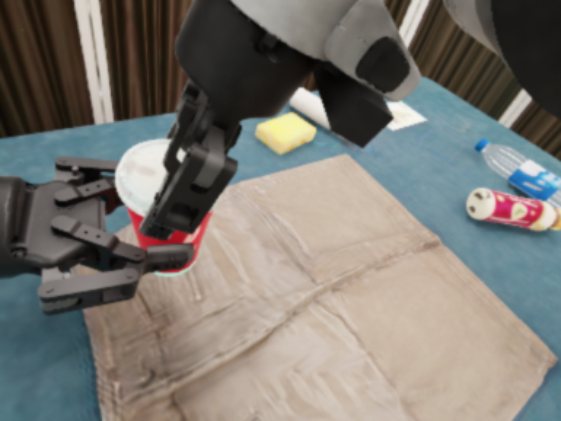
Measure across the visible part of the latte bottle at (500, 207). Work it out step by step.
Real size: about 16.2 cm
Opposite edges: (467, 201), (559, 220)
Apparent size = sqrt((559 - 467)^2 + (220 - 201)^2) = 94 px
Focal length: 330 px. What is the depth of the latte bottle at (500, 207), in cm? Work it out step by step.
Depth = focal length * real size / apparent size = 330 * 16.2 / 94 = 56.9 cm
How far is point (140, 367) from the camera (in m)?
0.32
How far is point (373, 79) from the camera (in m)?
0.18
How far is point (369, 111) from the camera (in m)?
0.18
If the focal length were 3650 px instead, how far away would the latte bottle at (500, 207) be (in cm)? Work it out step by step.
Depth = focal length * real size / apparent size = 3650 * 16.2 / 94 = 629.0 cm
